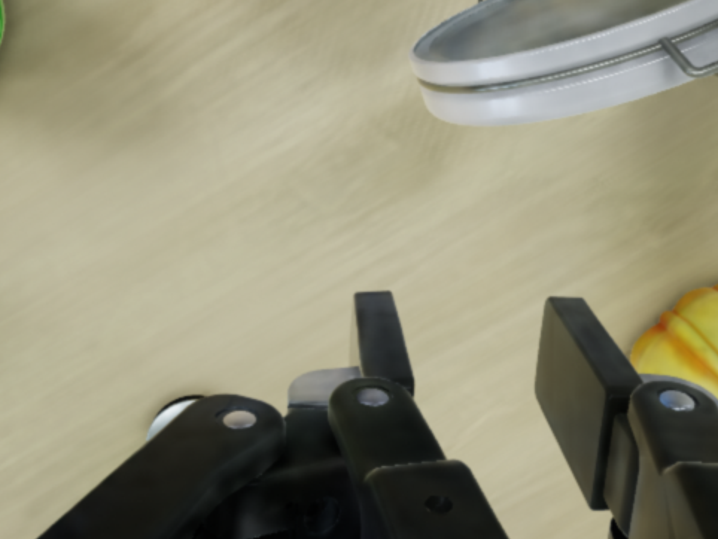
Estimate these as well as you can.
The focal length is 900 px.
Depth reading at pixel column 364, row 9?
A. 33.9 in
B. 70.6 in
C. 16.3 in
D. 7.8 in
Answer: C
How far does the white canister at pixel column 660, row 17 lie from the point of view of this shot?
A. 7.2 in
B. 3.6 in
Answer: A
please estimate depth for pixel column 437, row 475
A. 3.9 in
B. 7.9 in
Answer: A
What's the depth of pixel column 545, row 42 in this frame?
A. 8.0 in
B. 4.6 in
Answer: A
